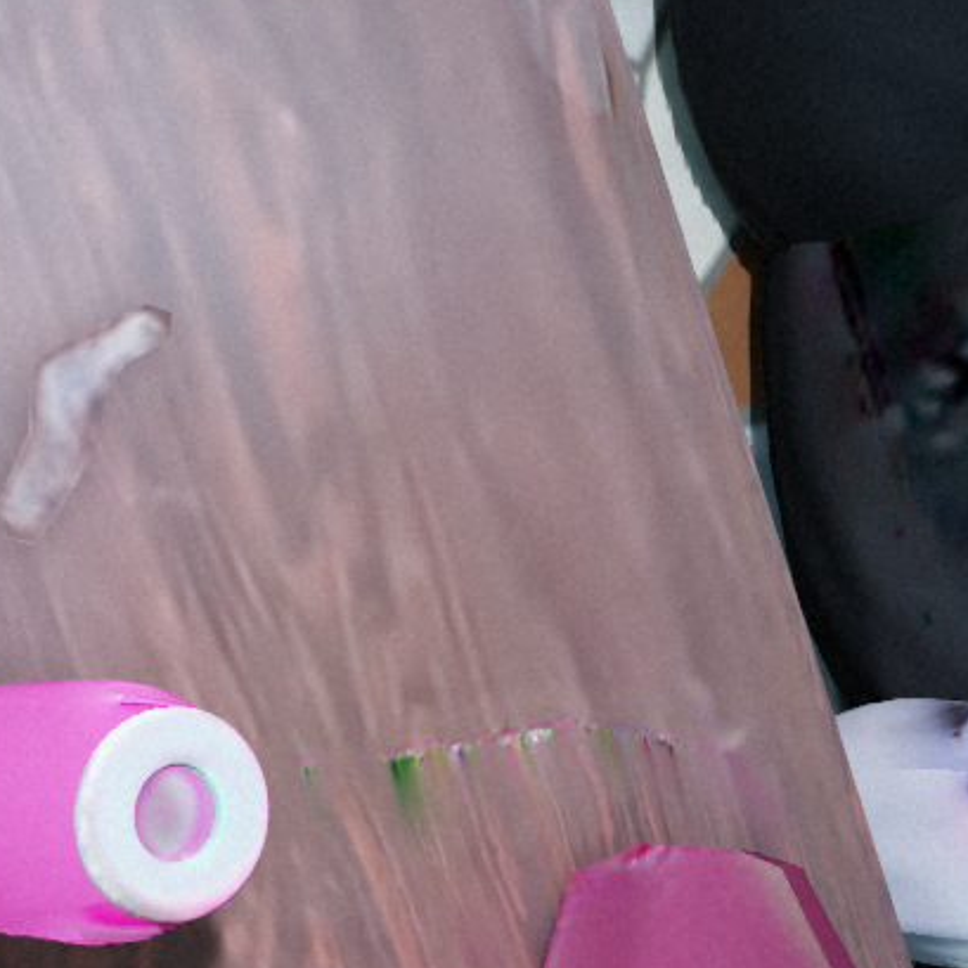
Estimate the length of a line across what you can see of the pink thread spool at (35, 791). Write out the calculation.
Actual size ≈ 3.9 cm
Opposite edges: (35, 681), (35, 939)
Size in pixels = 939 − 681 = 258 px
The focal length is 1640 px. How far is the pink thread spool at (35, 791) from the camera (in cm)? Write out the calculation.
Distance = focal length × actual size / size in pixels = 1640 × 3.9 / 258 = 24.8 cm
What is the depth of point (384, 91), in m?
0.403
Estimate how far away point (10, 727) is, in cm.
24.0
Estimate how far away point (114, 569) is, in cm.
34.4
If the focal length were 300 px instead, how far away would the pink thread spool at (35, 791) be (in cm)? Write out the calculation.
Distance = focal length × actual size / size in pixels = 300 × 3.9 / 258 = 4.5 cm
